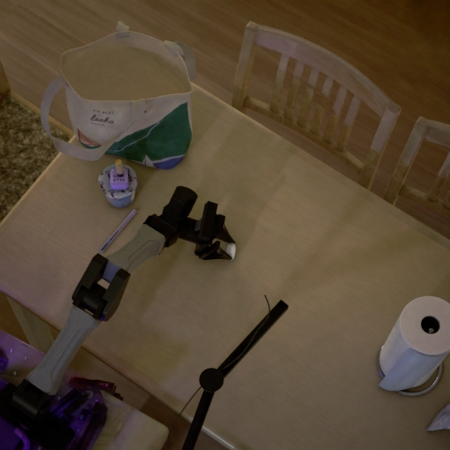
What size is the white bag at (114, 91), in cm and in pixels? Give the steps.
Real size ≈ 34.7 cm
Endpoints: (49, 84), (191, 101)
Apparent size = √((191 − 49)² + (101 − 84)²) = 143 px
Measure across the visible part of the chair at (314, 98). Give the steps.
Real size ≈ 47.3 cm
Endpoints: (240, 53), (387, 143)
Apparent size = √((387 − 240)² + (143 − 53)²) = 172 px
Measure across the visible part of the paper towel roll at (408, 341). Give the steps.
Real size ≈ 13.4 cm
Endpoints: (391, 331), (442, 360)
Apparent size = √((442 − 391)² + (360 − 331)²) = 59 px
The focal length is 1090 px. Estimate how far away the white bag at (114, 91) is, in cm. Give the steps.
Depth = focal length × real size ÷ apparent size = 1090 × 34.7 ÷ 143 = 264.5 cm
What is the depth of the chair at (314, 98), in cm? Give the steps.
Depth = focal length × real size ÷ apparent size = 1090 × 47.3 ÷ 172 = 299.8 cm
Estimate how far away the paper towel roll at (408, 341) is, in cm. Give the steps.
Depth = focal length × real size ÷ apparent size = 1090 × 13.4 ÷ 59 = 247.6 cm
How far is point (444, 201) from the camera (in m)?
3.037
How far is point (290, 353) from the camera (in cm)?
265.9
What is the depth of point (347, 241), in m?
2.777
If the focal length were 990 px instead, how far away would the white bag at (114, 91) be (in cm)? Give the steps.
Depth = focal length × real size ÷ apparent size = 990 × 34.7 ÷ 143 = 240.2 cm
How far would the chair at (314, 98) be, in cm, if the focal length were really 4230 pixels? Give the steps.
Depth = focal length × real size ÷ apparent size = 4230 × 47.3 ÷ 172 = 1163.2 cm
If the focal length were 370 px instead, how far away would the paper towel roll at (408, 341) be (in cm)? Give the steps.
Depth = focal length × real size ÷ apparent size = 370 × 13.4 ÷ 59 = 84.0 cm
